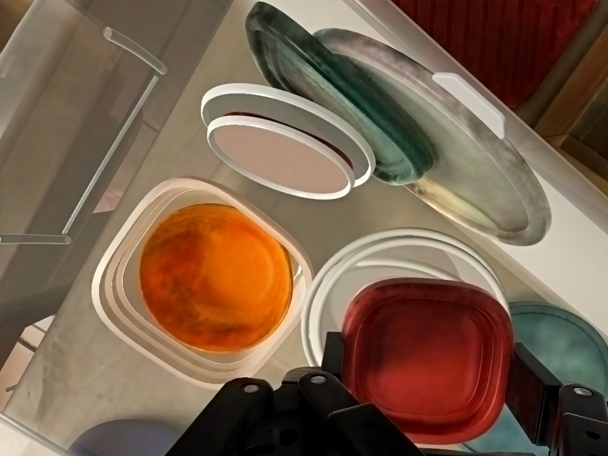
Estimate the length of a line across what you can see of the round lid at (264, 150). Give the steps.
Actual span ≈ 7.0 cm
Edge pixels: (207, 128), (353, 186)
Apparent span = √((353 - 207)² + (186 - 128)²) = 157 px
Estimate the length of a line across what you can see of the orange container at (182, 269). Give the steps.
Actual span ≈ 8.0 cm
Edge pixels: (151, 231), (276, 328)
Apparent span = √((276 - 151)² + (328 - 231)²) = 158 px
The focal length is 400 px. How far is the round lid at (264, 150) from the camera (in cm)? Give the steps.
Depth = focal length × actual span / apparent span = 400 × 7.0 / 157 = 17.8 cm
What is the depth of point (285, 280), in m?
0.222
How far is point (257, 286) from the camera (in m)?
0.233
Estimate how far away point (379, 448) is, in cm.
8.2
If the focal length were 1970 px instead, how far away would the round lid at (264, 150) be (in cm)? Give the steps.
Depth = focal length × actual span / apparent span = 1970 × 7.0 / 157 = 87.8 cm
